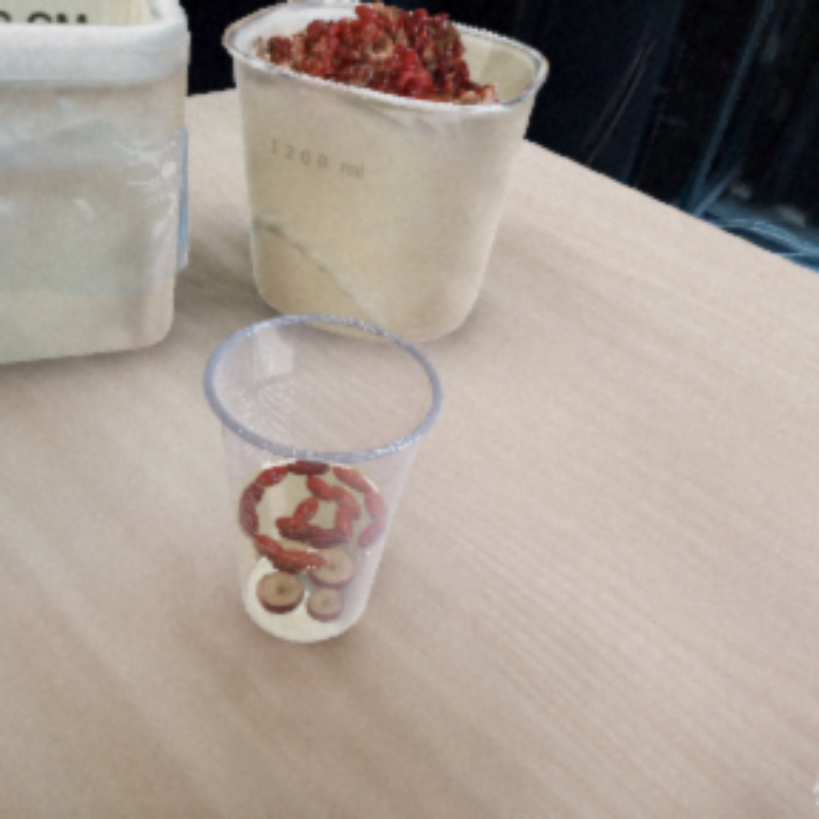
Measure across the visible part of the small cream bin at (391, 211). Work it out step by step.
Physical size: about 12.6 cm
Opposite edges: (245, 190), (497, 223)
Size in pixels = sqrt((497 - 245)^2 + (223 - 190)^2) = 254 px
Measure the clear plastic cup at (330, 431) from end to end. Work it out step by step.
Physical size: about 10.2 cm
Opposite edges: (309, 313), (363, 608)
Size in pixels = sqrt((363 - 309)^2 + (608 - 313)^2) = 300 px
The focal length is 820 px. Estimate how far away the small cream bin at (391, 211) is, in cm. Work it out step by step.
Depth = focal length * physical size / size in pixels = 820 * 12.6 / 254 = 40.7 cm
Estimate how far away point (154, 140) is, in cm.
32.9
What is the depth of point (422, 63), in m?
0.380
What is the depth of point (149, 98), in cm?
31.6
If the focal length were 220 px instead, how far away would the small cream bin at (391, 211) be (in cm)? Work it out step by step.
Depth = focal length * physical size / size in pixels = 220 * 12.6 / 254 = 10.9 cm
